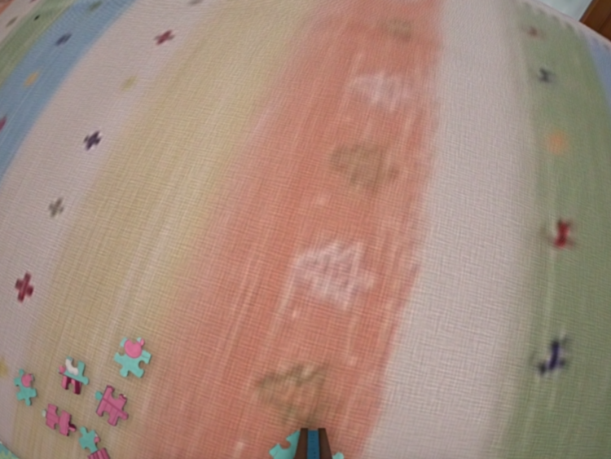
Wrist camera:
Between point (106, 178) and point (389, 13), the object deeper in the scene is point (389, 13).
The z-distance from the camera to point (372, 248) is 19.2 cm.
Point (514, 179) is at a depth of 20.9 cm.
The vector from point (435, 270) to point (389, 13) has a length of 23.9 cm.
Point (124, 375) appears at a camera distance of 16.4 cm.
